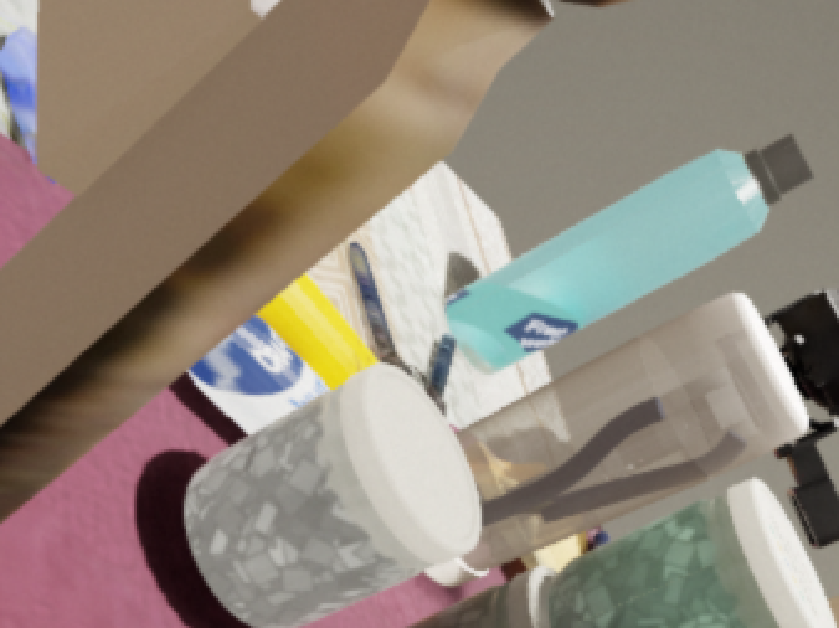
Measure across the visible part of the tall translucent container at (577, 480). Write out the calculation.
Actual size ≈ 9.5 cm
Edges: (508, 404), (572, 535)
Apparent size = sqrt((572 - 508)^2 + (535 - 404)^2) = 146 px
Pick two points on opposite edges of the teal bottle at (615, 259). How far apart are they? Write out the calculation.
Actual size ≈ 8.2 cm
Edges: (592, 216), (636, 299)
Apparent size = sqrt((636 - 592)^2 + (299 - 216)^2) = 94 px
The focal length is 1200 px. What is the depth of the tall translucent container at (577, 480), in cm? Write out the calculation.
Distance from the camera = focal length * actual size / apparent size = 1200 * 9.5 / 146 = 78.1 cm
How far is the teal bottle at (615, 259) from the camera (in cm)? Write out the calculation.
Distance from the camera = focal length * actual size / apparent size = 1200 * 8.2 / 94 = 104.7 cm
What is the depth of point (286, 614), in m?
0.583
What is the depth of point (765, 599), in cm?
57.6
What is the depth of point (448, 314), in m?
1.079
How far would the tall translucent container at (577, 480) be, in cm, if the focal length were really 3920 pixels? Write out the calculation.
Distance from the camera = focal length * actual size / apparent size = 3920 * 9.5 / 146 = 255.1 cm
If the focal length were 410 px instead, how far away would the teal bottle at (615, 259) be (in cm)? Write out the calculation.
Distance from the camera = focal length * actual size / apparent size = 410 * 8.2 / 94 = 35.8 cm
